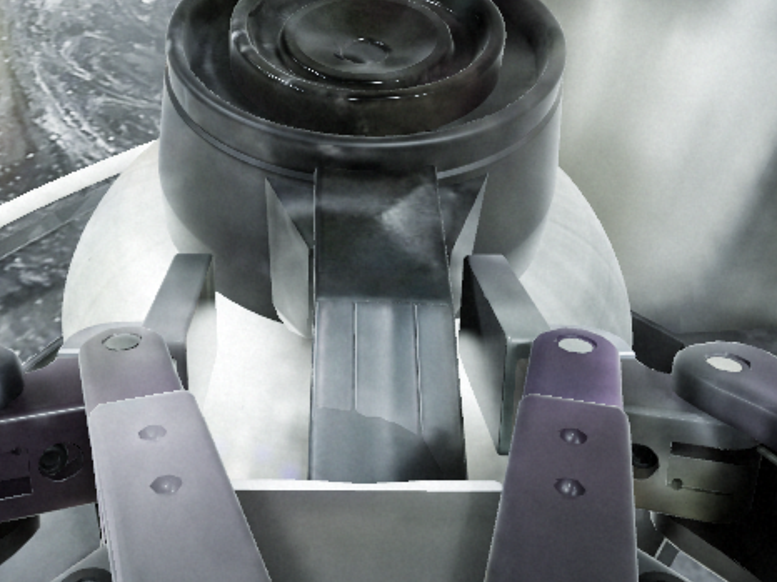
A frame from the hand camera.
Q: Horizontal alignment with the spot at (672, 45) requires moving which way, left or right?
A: right
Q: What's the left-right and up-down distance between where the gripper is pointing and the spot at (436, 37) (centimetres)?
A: right by 2.3 centimeters and up by 4.7 centimeters
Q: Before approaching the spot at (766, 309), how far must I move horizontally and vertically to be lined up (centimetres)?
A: right by 15.9 centimeters and down by 5.6 centimeters
